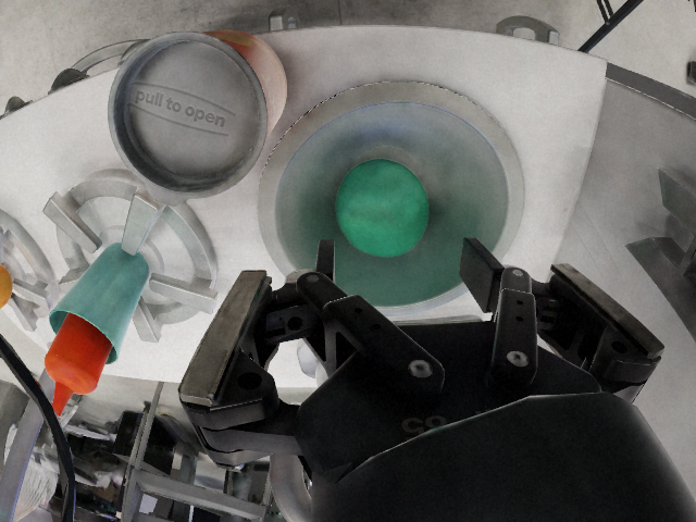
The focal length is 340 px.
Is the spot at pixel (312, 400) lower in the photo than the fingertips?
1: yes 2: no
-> 1
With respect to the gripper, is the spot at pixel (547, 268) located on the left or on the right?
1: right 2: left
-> 1
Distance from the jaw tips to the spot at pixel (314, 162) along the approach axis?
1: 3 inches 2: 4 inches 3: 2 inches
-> 1
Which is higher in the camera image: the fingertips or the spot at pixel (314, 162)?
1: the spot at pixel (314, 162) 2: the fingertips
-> 1
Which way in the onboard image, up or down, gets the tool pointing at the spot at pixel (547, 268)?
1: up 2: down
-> 2
